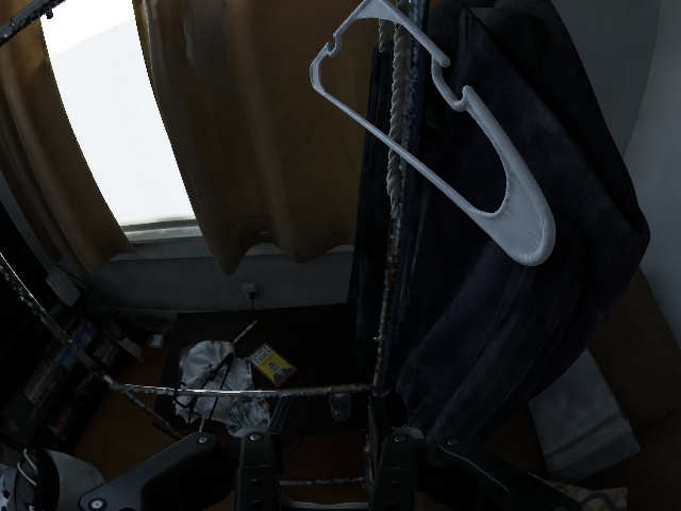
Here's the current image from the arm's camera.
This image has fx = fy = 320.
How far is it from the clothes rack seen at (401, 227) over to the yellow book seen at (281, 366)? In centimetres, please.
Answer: approx. 93.9 cm
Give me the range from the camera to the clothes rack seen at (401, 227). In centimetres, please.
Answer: approx. 35.2 cm
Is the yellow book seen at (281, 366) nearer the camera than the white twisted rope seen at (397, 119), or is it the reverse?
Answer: the white twisted rope
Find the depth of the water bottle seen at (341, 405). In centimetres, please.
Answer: approx. 87.1 cm
